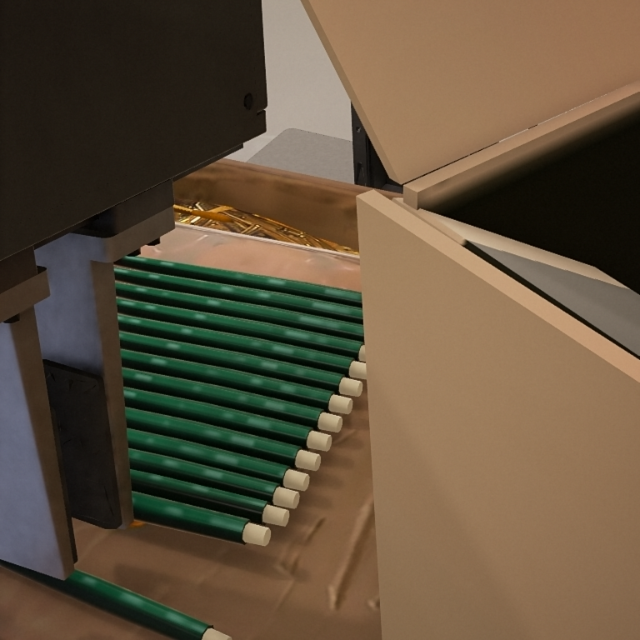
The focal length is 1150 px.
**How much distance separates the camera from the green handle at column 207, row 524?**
30.8 cm.

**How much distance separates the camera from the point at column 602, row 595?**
15.3 cm.

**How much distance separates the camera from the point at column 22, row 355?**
25.3 cm.

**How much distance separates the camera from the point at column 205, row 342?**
38.1 cm.

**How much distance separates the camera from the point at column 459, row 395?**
16.4 cm.

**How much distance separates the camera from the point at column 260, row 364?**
36.6 cm.

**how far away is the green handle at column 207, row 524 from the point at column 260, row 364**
7.2 cm.

